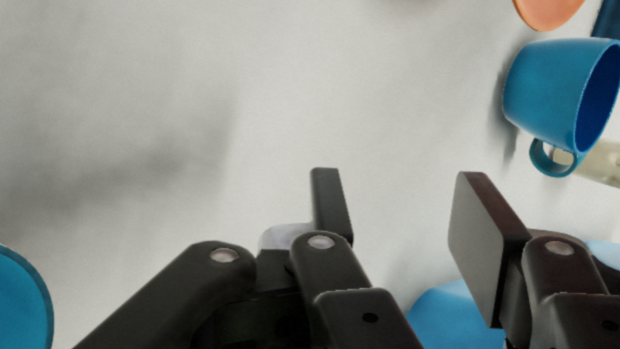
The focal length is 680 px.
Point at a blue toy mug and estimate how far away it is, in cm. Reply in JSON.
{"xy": [563, 106], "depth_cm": 32.1}
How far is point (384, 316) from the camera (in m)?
0.098
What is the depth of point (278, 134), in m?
0.228
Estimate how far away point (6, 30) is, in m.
0.149
